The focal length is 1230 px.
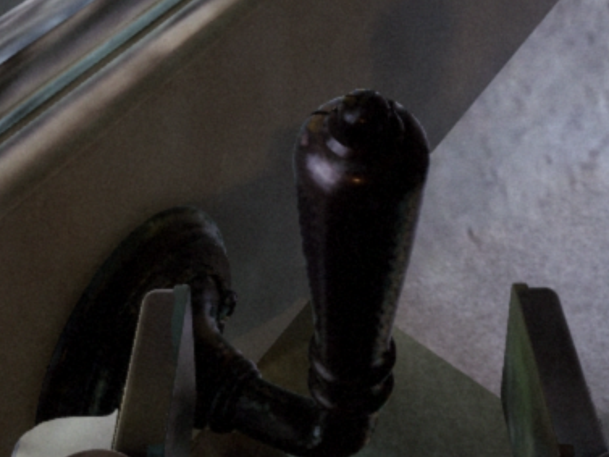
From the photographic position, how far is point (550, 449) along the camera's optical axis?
15.1 cm

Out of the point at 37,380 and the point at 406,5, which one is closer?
the point at 37,380

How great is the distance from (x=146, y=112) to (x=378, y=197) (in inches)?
3.15

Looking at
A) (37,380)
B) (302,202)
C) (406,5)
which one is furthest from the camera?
(406,5)

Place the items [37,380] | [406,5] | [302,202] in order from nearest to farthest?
[302,202], [37,380], [406,5]

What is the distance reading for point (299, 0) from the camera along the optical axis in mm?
289

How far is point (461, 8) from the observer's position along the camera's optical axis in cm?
41.0

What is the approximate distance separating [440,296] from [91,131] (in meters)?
1.268

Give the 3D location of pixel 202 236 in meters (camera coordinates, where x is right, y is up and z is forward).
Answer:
(-0.023, -0.002, 0.273)

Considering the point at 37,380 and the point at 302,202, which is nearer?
the point at 302,202

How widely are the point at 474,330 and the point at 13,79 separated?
1288mm

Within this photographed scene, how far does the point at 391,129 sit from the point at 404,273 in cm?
3.2

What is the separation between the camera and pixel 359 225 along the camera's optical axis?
181mm

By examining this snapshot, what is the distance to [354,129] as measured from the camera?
0.175m

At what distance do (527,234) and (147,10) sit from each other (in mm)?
1145

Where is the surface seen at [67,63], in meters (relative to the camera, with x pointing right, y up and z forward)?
(-0.045, 0.031, 0.232)

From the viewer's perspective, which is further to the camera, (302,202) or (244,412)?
(244,412)

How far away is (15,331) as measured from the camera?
0.230 metres

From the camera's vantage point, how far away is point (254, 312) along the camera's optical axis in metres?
0.343

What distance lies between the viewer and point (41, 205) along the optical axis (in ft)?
0.725

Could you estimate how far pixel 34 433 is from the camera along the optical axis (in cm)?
15.3

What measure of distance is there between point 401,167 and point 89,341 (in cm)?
9.6

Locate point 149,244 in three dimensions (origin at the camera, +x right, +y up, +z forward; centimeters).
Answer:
(-3.2, -0.3, 25.6)
